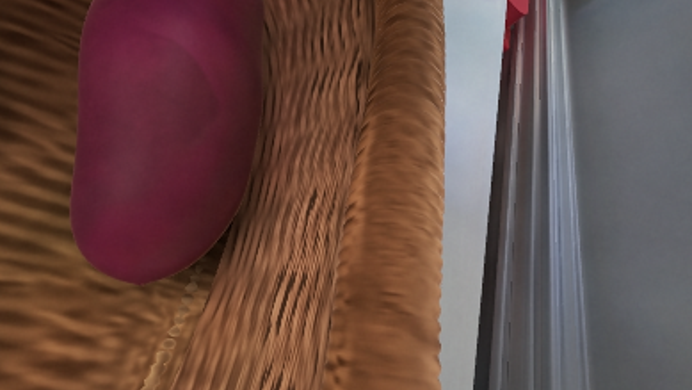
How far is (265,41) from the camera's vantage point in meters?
0.12

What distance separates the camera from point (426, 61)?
0.218 ft

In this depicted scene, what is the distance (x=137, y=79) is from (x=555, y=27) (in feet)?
2.20

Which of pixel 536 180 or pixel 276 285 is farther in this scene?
pixel 536 180

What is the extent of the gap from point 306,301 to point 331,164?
3.7 cm

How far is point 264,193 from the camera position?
96 mm

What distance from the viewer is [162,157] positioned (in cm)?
6.2

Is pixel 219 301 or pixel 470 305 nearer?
pixel 219 301

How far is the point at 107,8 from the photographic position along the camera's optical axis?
0.220 feet

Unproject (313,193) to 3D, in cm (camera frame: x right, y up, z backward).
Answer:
(-0.9, 0.0, -8.3)

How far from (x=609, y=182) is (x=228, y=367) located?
451 millimetres

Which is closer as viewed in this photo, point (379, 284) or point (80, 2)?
point (379, 284)

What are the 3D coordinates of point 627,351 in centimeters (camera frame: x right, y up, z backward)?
(25.4, -14.2, -27.7)

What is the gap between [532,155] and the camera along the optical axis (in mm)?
393

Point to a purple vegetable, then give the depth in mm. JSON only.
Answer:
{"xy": [185, 141], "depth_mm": 65}

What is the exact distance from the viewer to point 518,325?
0.30 m

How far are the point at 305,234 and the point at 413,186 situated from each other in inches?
1.45

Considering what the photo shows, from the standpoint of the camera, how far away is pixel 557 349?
0.27 m
